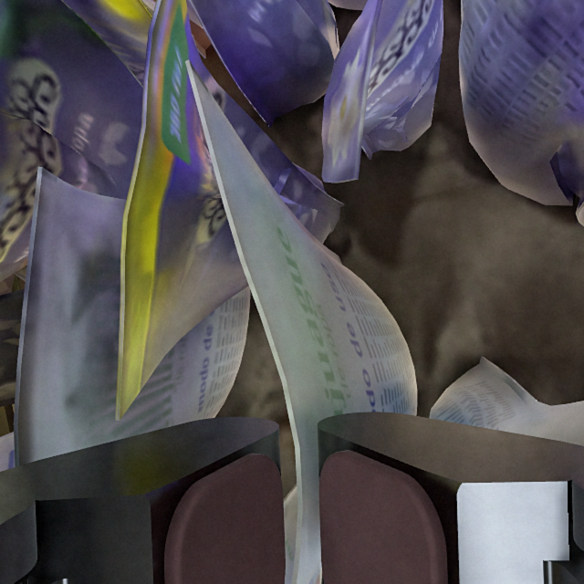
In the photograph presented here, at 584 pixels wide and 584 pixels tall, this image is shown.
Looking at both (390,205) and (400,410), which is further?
(390,205)

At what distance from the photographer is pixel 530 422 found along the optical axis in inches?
6.33

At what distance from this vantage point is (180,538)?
83 mm

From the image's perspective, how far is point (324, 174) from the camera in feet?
0.452

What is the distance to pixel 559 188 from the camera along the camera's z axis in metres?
0.253

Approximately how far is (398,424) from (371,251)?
7.36 inches

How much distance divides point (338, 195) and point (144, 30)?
5.70 inches

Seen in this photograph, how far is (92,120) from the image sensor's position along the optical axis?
0.197 metres

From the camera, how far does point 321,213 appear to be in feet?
0.848

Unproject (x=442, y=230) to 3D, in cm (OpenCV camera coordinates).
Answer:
(7.0, -2.9, 28.9)

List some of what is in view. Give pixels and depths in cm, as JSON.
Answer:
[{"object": "white sachet", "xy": [329, 356], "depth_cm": 15.6}]

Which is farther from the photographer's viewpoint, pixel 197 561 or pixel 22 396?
pixel 22 396

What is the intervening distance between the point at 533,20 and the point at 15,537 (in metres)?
0.169

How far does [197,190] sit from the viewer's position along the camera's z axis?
0.503 feet

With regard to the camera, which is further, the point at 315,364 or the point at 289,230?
the point at 289,230

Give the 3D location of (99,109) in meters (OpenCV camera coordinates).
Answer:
(-0.061, -0.058, 0.196)

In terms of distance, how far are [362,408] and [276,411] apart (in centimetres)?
14.3

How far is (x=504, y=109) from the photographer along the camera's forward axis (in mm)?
207
